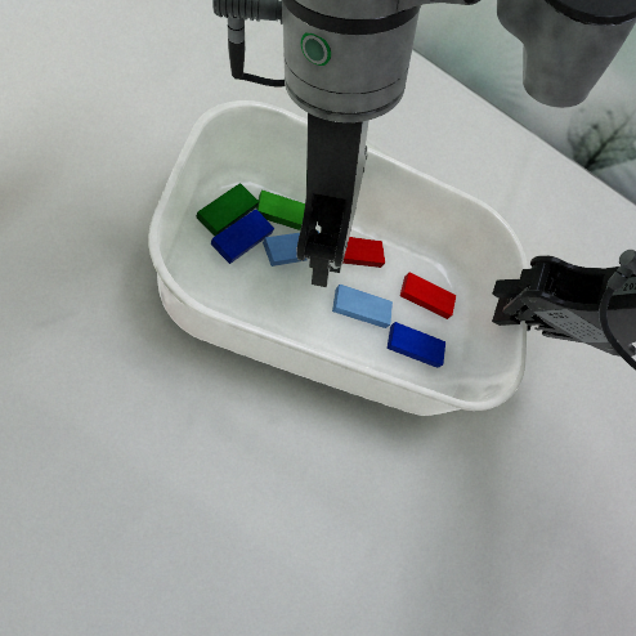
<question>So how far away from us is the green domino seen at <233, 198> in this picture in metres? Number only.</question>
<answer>0.386</answer>
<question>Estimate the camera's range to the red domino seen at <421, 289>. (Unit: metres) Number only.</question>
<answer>0.415</answer>
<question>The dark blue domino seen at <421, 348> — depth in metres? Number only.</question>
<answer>0.393</answer>
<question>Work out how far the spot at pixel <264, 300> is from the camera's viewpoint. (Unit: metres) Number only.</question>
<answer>0.371</answer>
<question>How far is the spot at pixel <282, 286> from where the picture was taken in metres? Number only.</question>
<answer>0.381</answer>
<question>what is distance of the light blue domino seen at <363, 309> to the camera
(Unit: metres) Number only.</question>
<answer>0.388</answer>
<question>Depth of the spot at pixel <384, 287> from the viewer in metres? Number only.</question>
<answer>0.413</answer>
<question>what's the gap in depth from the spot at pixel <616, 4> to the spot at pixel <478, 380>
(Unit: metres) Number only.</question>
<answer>0.198</answer>
